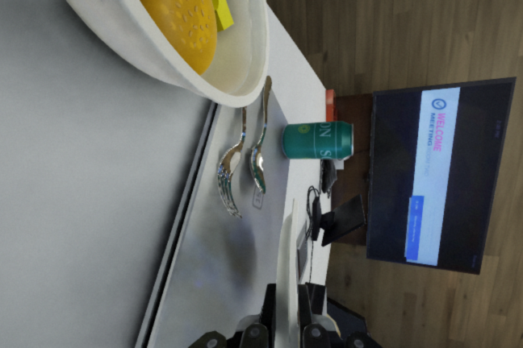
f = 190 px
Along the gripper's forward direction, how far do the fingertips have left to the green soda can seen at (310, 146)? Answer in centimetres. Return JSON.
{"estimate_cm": 19.1}
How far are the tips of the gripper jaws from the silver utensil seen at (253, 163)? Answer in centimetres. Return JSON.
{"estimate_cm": 14.9}
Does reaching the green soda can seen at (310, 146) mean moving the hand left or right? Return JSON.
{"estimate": "right"}
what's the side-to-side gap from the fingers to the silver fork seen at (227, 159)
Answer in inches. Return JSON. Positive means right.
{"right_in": -2.2}
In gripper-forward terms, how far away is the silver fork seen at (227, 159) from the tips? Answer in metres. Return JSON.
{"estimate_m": 0.049}
